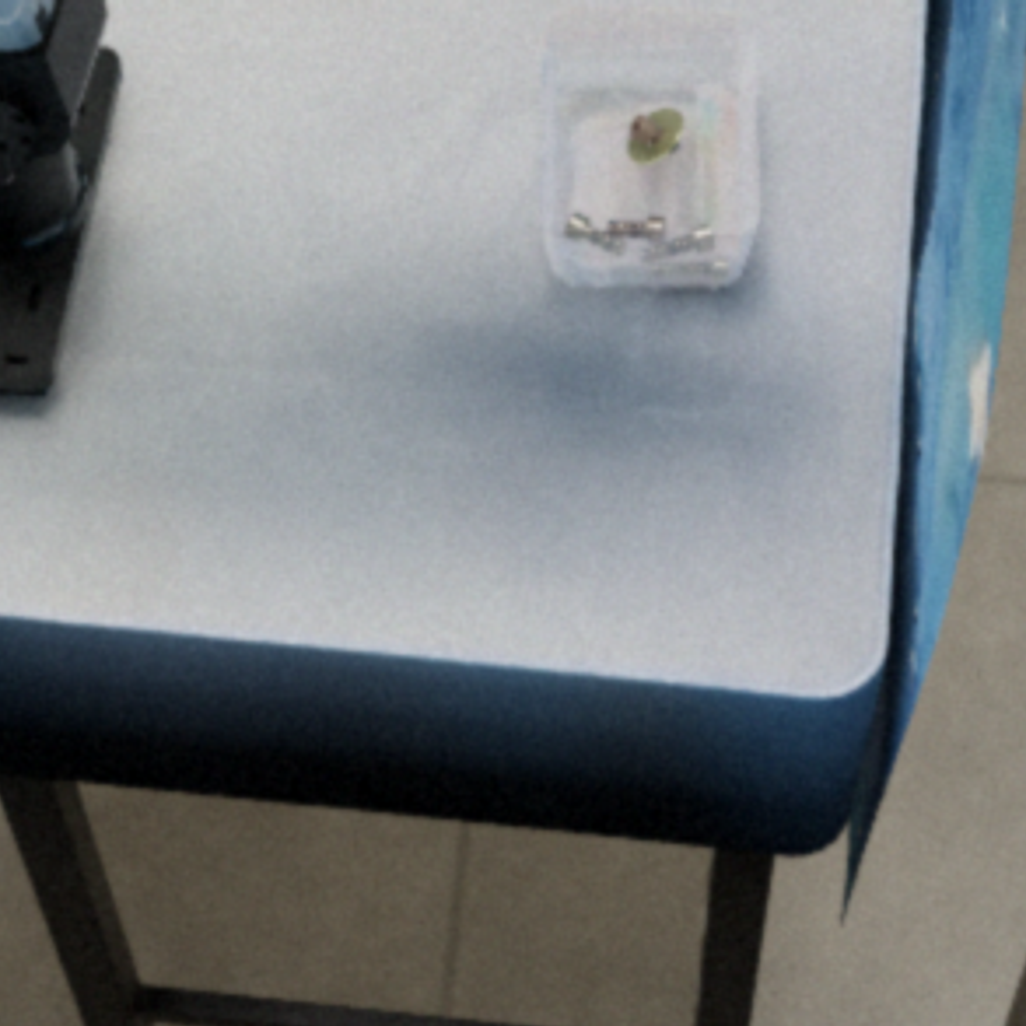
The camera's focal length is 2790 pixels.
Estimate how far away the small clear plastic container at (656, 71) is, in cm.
135.6
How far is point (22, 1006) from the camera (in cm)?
191.2
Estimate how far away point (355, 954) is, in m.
1.936
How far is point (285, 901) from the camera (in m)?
1.956
